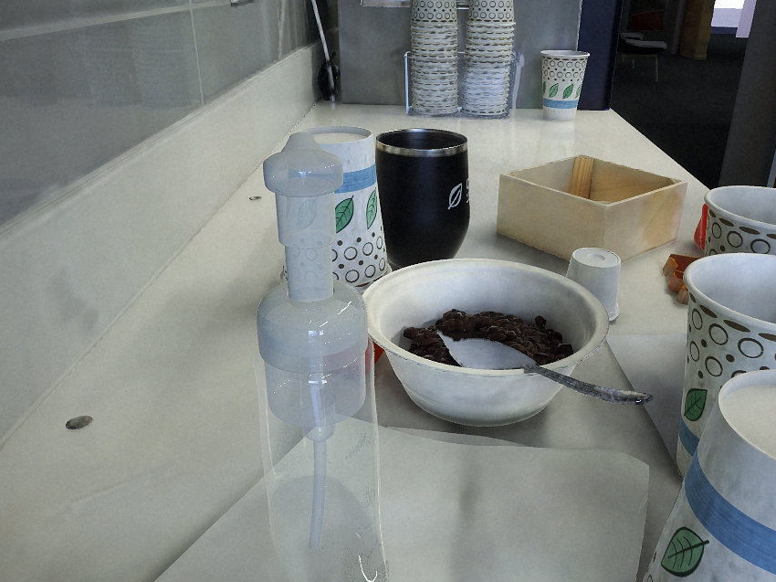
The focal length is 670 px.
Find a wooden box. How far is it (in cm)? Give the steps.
Pixel: (638, 221)
Edge pixels: (498, 192), (679, 228)
Span in the image = sqrt((679 - 498)^2 + (228 - 192)^2) = 185 px
Real span ≈ 18.6 cm
Distance = focal length * real span / span in the image = 670 * 18.6 / 185 = 67.4 cm
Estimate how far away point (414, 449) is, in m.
0.362
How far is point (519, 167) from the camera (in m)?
0.937
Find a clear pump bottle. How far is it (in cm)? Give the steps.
Pixel: (345, 517)
Edge pixels: (264, 467), (379, 459)
Span in the image = sqrt((379 - 264)^2 + (467 - 459)^2) = 115 px
Real span ≈ 4.7 cm
Distance = focal length * real span / span in the image = 670 * 4.7 / 115 = 27.4 cm
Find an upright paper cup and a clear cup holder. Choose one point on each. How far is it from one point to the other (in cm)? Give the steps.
Upright paper cup: at (562, 100), depth ≈ 122.1 cm
Clear cup holder: at (465, 87), depth ≈ 121.1 cm
Gap in the image plane ≈ 18.0 cm
Depth gap = 122.1 - 121.1 = 1.0 cm
Straight-line distance = sqrt(gap in the image plane^2 + depth gap^2) = sqrt(18.0^2 + 1.0^2) = 18.0 cm
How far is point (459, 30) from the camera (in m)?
1.273
